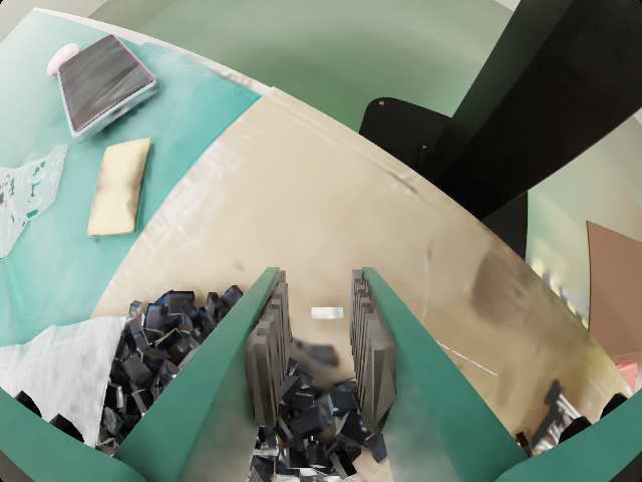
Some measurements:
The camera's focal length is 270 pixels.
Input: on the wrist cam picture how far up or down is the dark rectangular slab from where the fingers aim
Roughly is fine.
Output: Up: 13 cm
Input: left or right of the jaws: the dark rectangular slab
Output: Left
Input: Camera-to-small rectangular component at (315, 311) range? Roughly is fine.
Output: Around 11 cm
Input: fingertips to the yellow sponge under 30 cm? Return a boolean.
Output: True
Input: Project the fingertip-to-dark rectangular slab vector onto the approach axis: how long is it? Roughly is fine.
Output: Around 8 cm
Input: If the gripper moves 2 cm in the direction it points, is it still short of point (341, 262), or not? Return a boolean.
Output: True
